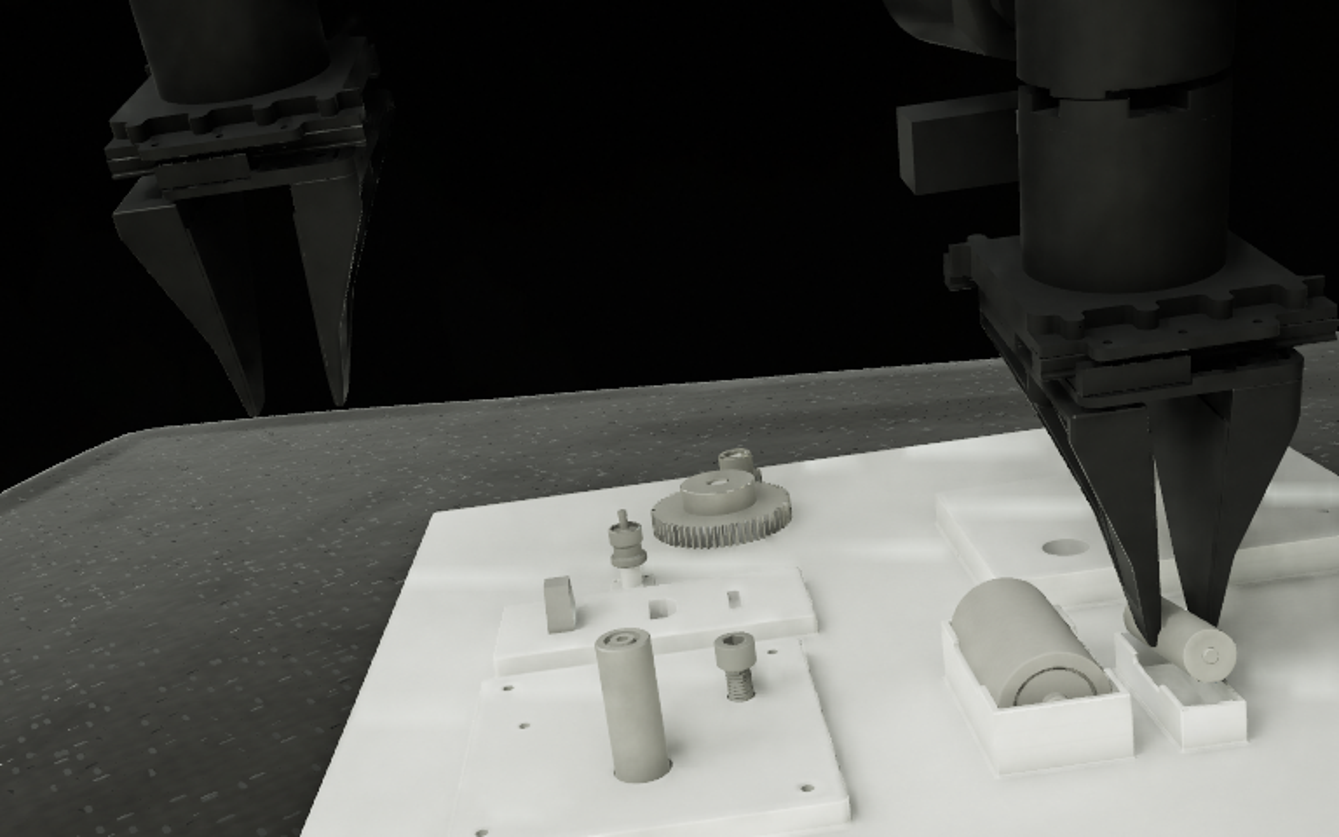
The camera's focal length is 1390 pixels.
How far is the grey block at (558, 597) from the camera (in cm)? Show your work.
Physical size: about 2.1 cm
Edge pixels: (556, 577), (563, 632)
Size in pixels = sqrt((563 - 556)^2 + (632 - 577)^2) = 55 px
Distance = focal length * physical size / size in pixels = 1390 * 2.1 / 55 = 53.1 cm
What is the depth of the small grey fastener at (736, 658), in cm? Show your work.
Physical size: about 2.2 cm
Edge pixels: (733, 633), (741, 702)
Size in pixels = sqrt((741 - 733)^2 + (702 - 633)^2) = 69 px
Distance = focal length * physical size / size in pixels = 1390 * 2.2 / 69 = 44.3 cm
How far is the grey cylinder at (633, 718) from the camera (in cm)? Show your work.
Physical size: about 4.4 cm
Edge pixels: (620, 628), (643, 782)
Size in pixels = sqrt((643 - 620)^2 + (782 - 628)^2) = 156 px
Distance = focal length * physical size / size in pixels = 1390 * 4.4 / 156 = 39.2 cm
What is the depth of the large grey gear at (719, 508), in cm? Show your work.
Physical size: about 6.1 cm
Edge pixels: (652, 517), (789, 500)
Size in pixels = sqrt((789 - 652)^2 + (517 - 500)^2) = 138 px
Distance = focal length * physical size / size in pixels = 1390 * 6.1 / 138 = 61.4 cm
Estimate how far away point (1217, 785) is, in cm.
37.1
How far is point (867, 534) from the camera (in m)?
0.588
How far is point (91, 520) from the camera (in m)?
0.795
